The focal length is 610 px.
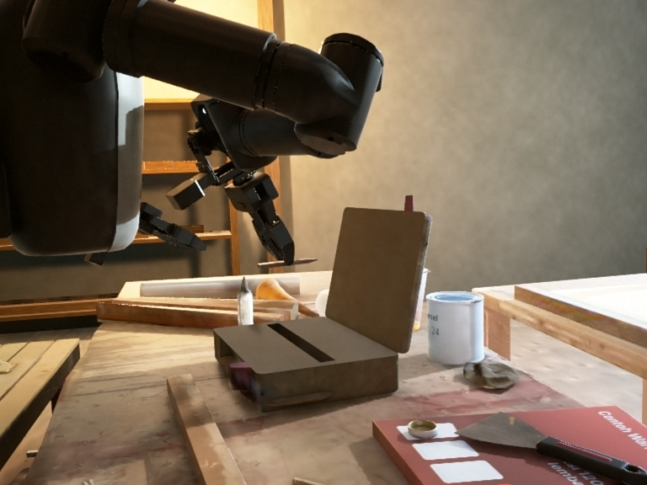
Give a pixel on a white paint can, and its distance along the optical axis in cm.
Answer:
(448, 317), 114.0 cm

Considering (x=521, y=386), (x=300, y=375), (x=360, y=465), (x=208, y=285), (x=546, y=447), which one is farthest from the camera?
(x=208, y=285)

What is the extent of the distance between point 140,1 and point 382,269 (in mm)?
638

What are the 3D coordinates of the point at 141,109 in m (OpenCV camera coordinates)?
(-0.250, -0.183, 0.834)

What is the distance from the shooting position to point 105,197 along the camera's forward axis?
0.79m

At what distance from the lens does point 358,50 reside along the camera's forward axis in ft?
2.20

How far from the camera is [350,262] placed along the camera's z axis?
1.23 metres

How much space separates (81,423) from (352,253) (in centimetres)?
58.6

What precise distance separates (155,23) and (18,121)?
0.24 m

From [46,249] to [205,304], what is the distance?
31.39 inches

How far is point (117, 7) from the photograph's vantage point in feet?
2.04

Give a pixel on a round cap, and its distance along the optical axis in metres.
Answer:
[424,429], 0.795 metres

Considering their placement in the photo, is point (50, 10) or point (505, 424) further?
point (505, 424)

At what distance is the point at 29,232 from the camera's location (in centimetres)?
78.2

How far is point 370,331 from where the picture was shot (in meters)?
1.10

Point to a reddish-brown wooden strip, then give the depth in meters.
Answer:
[198,317], 1.499 meters

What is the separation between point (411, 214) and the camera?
105.1cm

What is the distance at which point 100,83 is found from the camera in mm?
756

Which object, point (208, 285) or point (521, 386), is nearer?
point (521, 386)

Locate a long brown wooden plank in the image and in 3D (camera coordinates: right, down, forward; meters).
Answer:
(208,454), at (-0.141, 0.260, 0.742)

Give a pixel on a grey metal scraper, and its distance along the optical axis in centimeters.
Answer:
(616, 470), 64.6 centimeters

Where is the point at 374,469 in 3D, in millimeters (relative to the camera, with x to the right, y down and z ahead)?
(63, 279, 745)
